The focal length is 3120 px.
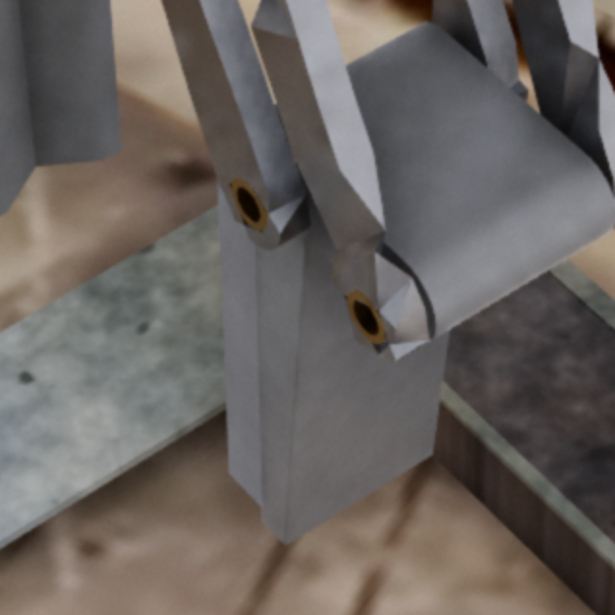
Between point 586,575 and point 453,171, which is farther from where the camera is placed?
point 586,575

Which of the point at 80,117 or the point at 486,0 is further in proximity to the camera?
the point at 80,117

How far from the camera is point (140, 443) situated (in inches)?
15.35

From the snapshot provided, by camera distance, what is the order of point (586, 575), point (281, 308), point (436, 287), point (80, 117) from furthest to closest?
1. point (80, 117)
2. point (586, 575)
3. point (281, 308)
4. point (436, 287)

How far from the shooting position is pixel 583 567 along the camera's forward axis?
0.377 m

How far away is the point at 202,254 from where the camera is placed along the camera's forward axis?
0.410 m

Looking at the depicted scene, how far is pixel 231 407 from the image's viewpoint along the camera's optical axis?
36.4 cm

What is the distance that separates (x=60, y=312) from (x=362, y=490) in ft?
0.179

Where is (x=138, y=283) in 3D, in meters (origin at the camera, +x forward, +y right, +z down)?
(0.407, -0.022, -0.003)

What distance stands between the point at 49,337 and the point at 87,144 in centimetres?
2.6

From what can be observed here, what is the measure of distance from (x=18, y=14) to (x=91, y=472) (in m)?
0.057

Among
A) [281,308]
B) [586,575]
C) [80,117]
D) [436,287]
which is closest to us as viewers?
[436,287]

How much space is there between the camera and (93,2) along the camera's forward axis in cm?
38.8

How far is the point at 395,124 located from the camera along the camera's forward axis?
1.043 feet

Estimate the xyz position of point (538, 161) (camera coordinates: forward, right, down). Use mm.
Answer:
(314, 23, -15)

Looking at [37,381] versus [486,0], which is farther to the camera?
[37,381]

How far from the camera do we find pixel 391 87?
0.321 metres

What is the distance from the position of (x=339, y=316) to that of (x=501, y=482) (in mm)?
54

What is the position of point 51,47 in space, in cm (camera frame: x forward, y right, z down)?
(39.3, -3.2, -3.3)

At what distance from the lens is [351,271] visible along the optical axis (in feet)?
1.004

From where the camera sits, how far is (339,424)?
0.356 meters

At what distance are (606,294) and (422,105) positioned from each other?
0.083 m

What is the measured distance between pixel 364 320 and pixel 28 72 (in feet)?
0.328
